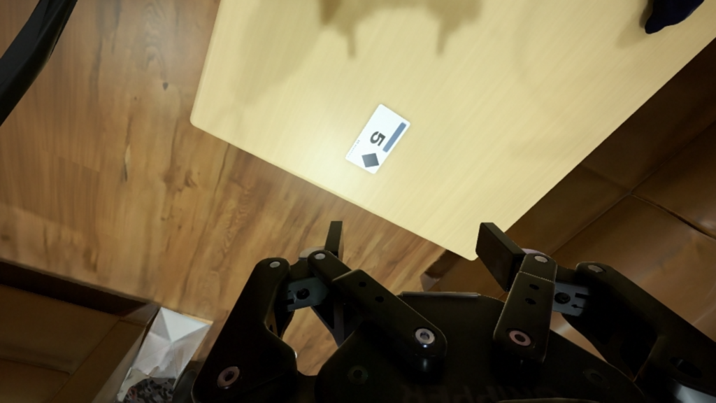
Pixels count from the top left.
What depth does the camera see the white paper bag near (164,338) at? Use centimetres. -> about 110.5cm
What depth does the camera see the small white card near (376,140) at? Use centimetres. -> about 34.5cm
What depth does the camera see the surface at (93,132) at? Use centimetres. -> about 76.1cm
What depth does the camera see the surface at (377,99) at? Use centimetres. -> about 32.0cm
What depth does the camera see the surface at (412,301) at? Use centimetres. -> about 9.1cm
